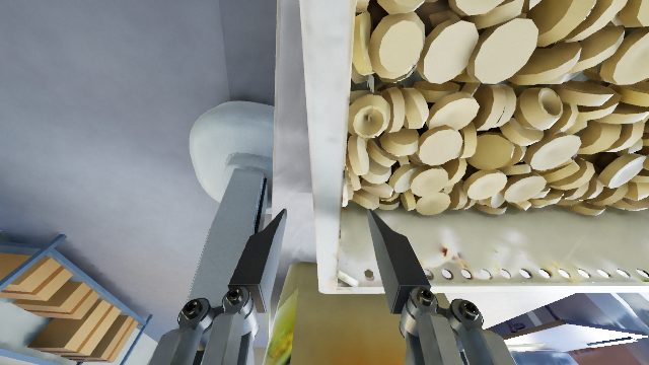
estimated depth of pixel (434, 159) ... 18.2 cm
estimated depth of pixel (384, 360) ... 28.3 cm
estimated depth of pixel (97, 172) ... 119.4 cm
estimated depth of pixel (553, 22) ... 12.6 cm
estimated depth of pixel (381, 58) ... 13.1 cm
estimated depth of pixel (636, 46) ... 12.6 cm
